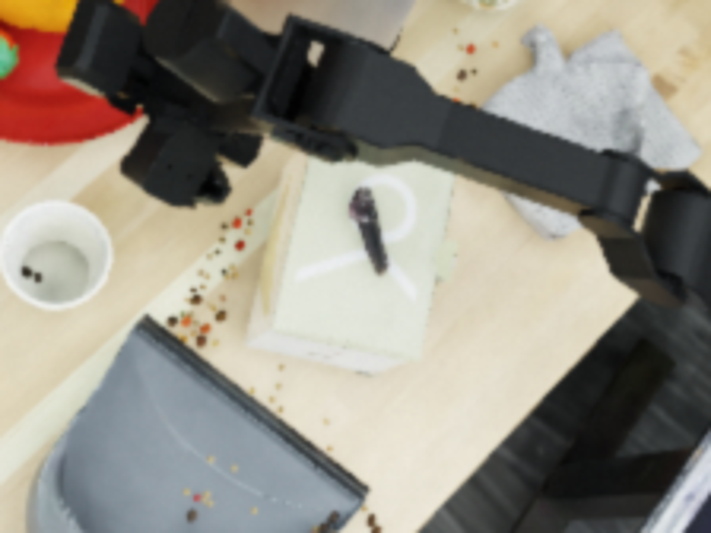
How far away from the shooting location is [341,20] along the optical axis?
3.925ft

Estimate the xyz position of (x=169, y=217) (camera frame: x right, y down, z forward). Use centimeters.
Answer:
(-15.2, -4.1, 129.6)

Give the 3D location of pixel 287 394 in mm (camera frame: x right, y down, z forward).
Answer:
(-55, 105, 1293)

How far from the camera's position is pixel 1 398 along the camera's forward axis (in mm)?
1249

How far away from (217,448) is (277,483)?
0.056 m

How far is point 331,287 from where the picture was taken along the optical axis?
1159 millimetres

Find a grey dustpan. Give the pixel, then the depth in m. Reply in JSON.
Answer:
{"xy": [93, 515], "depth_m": 1.244}

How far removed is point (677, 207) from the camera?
1.047 m

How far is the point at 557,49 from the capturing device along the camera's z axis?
1.364 metres

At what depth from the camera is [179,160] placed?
1.094 m

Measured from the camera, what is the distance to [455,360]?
132.5 centimetres

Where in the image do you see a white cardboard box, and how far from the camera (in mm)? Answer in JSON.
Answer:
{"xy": [312, 315], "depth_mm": 1152}

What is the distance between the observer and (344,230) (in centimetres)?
116.7
